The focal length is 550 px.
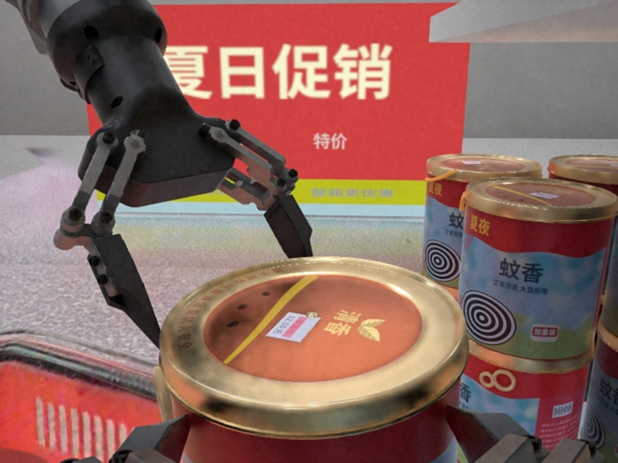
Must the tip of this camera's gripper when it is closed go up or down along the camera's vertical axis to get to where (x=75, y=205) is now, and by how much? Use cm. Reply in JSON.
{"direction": "up", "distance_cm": 8.5}

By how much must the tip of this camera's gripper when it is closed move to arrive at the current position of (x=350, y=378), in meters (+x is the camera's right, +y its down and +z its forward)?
(0.012, -0.019, -0.022)

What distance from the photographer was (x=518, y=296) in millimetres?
493

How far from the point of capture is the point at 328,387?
198mm

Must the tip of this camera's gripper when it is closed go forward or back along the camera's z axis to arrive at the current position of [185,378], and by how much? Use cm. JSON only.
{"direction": "back", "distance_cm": 2.0}

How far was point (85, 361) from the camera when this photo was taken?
538mm

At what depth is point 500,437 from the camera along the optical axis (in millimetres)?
164

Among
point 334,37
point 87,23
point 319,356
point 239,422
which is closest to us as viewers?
point 239,422

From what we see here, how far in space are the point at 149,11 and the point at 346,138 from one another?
6.128ft

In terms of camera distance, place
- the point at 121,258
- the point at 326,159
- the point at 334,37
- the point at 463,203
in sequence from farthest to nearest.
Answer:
the point at 326,159, the point at 334,37, the point at 463,203, the point at 121,258

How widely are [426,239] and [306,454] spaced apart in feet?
1.720

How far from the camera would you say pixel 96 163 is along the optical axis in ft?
0.860

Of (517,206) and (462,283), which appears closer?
(517,206)

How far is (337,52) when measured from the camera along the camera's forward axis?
6.767ft

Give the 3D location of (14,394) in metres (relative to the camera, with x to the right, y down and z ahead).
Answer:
(-0.308, 0.171, 0.580)

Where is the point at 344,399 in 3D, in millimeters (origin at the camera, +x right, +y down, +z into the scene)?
(12, 57, 188)

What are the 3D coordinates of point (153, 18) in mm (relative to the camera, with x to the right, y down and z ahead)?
(-90, -123, 319)

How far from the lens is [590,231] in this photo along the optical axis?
0.470 meters

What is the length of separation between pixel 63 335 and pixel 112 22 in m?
0.401

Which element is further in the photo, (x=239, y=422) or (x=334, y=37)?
(x=334, y=37)

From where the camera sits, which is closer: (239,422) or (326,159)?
(239,422)

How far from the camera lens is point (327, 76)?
209.0 centimetres

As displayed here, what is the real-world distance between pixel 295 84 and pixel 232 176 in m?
1.834

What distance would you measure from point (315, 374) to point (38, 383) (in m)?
0.464

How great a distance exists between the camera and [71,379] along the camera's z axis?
21.90 inches

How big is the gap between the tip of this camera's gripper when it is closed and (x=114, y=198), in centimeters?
13.3

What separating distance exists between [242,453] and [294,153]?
79.58 inches
